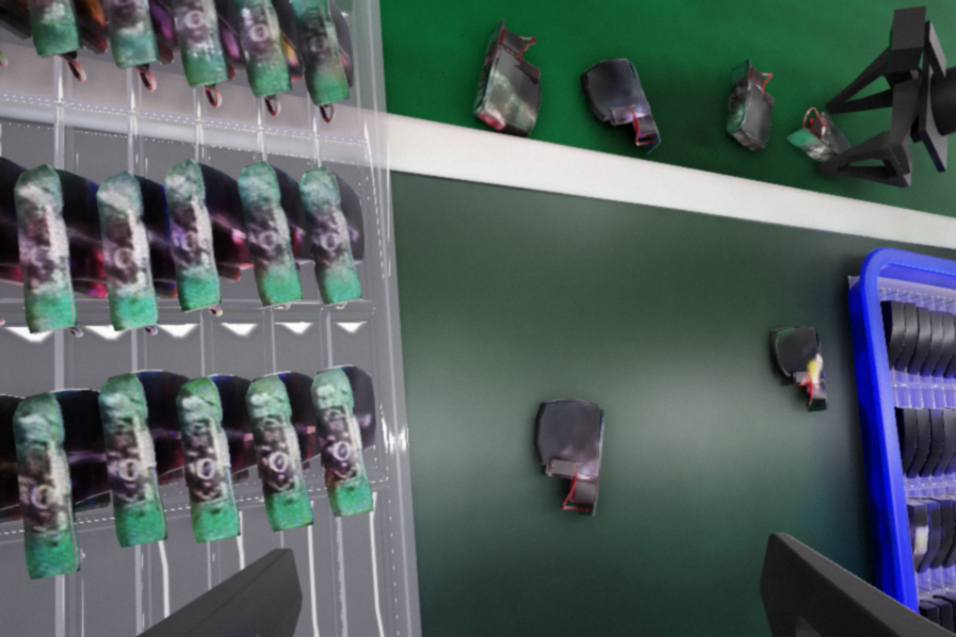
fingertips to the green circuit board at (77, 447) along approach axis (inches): 5.3
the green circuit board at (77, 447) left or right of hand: left
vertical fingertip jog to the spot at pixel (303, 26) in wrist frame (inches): up by 4.7
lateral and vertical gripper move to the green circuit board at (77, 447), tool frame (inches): left by 8.0 and down by 2.4
